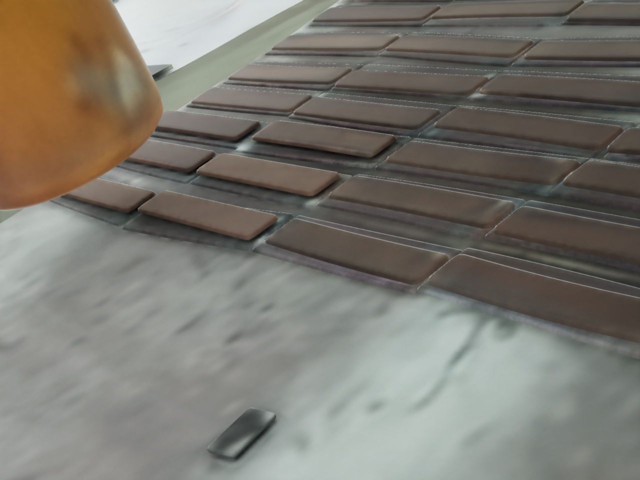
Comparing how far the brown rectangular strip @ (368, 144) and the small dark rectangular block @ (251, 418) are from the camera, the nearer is the small dark rectangular block.
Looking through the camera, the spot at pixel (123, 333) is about 33.1cm away.
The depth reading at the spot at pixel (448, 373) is 25.9cm.
